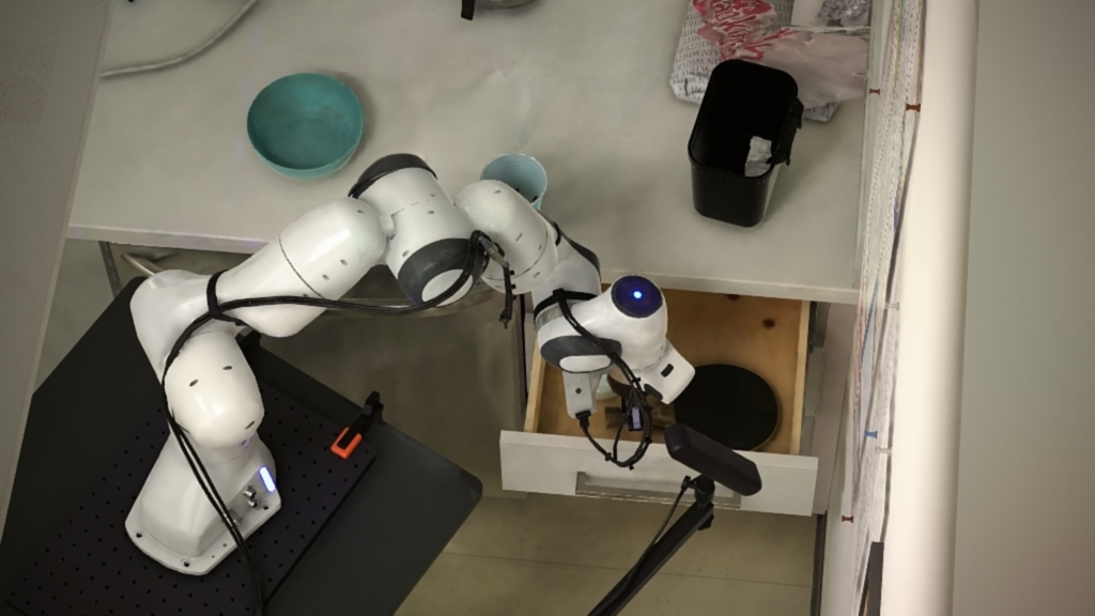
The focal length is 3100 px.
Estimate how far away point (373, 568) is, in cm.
419.3
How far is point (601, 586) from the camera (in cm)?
514.5
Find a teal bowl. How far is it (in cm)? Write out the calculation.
Location: (320, 143)
Edge pixels: (247, 126), (362, 126)
Apparent size = 362 - 247 = 115 px
True size ≈ 16.8 cm
Depth = focal length * true size / apparent size = 3100 * 16.8 / 115 = 452.9 cm
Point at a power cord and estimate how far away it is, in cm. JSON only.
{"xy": [116, 72], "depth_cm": 461.2}
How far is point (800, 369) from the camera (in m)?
4.444
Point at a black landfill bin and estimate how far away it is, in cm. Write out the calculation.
Location: (753, 94)
Edge pixels: (717, 220), (767, 66)
Apparent size = sqrt((767 - 717)^2 + (220 - 66)^2) = 162 px
True size ≈ 23.1 cm
Depth = focal length * true size / apparent size = 3100 * 23.1 / 162 = 442.0 cm
